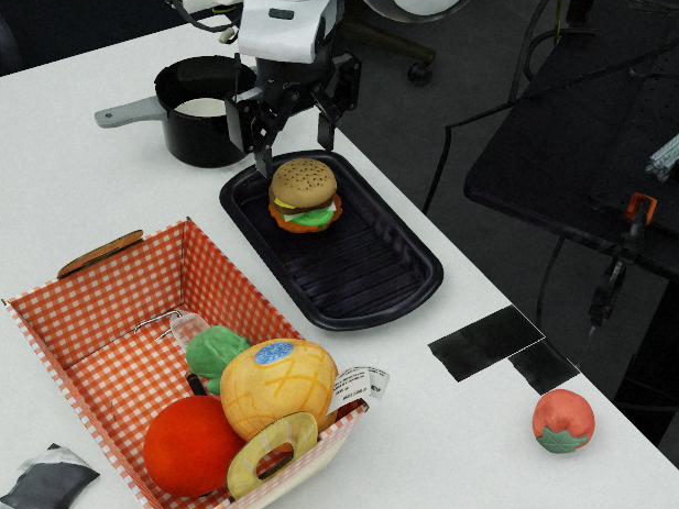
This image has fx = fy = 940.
<question>Depth of the toy hamburger at (x=306, y=181) from the viewer? Reply in plain English.</question>
<answer>Around 95.2 cm.</answer>
<question>Please report the distance between the lens and the round red toy at (x=555, y=430). Reply in plain English.</question>
<answer>I'd say 80.2 cm.</answer>
<question>From the camera's viewpoint, is the spot at (x=558, y=283) closer in than the red plush fruit at (x=172, y=443)? Return a boolean.</question>
<answer>false</answer>
<question>Quick one: depth of the swivel chair at (x=365, y=32)? Reply in plain English.</question>
<answer>246.0 cm or so.</answer>
<question>How far does the orange pineapple plush at (x=281, y=373) lie from the point of view of this shot? Reply in plain English.</question>
<answer>69.8 cm from the camera.</answer>
